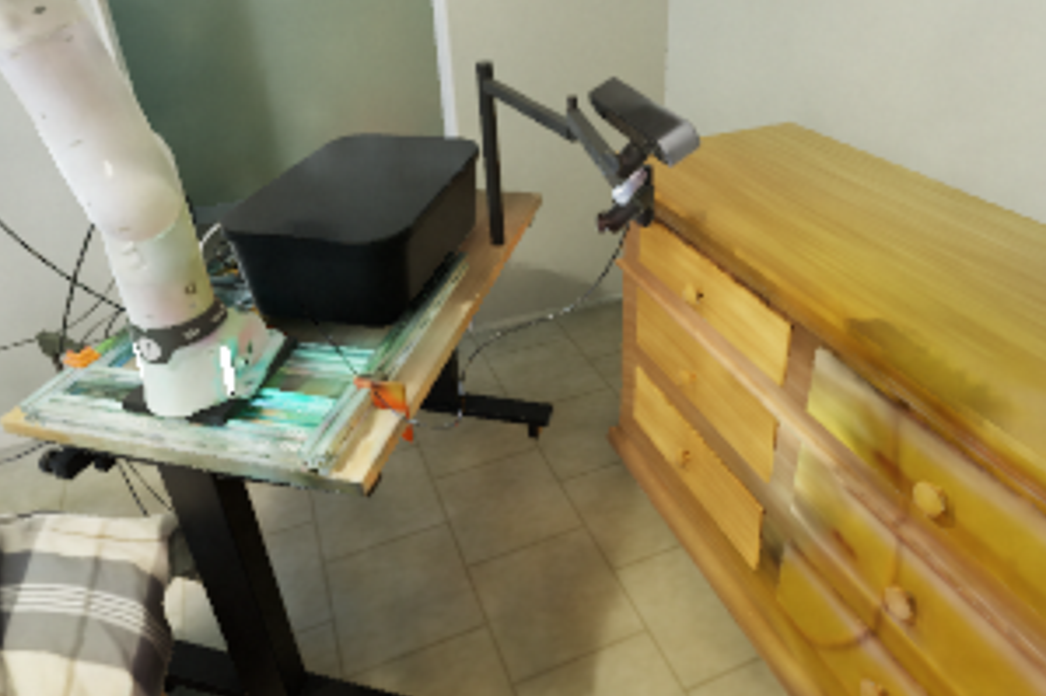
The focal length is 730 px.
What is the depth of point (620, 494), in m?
1.902
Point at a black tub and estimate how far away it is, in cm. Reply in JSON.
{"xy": [400, 204], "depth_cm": 131.2}
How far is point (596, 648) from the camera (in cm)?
152.9
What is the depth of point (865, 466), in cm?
109.6
